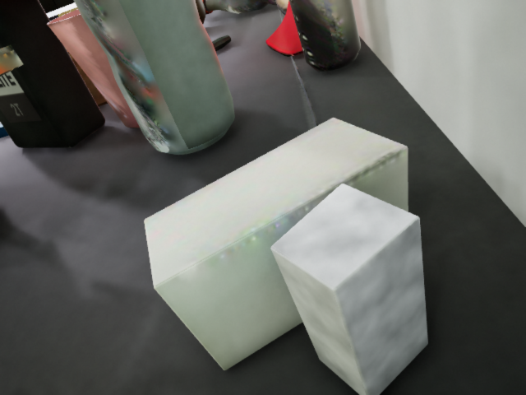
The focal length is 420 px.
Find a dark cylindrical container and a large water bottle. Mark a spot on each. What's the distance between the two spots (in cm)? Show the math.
Dark cylindrical container: at (328, 38), depth ≈ 41.9 cm
Large water bottle: at (185, 93), depth ≈ 33.8 cm
Offset across the image ≈ 14.7 cm
Depth offset = 41.9 − 33.8 = 8.1 cm
Straight-line distance = √(offset across the image² + depth offset²) = √(14.7² + 8.1²) = 16.8 cm
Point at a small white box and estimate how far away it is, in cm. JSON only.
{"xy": [349, 294], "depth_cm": 12.3}
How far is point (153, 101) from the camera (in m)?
0.34
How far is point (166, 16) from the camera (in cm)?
30.9
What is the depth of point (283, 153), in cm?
20.0
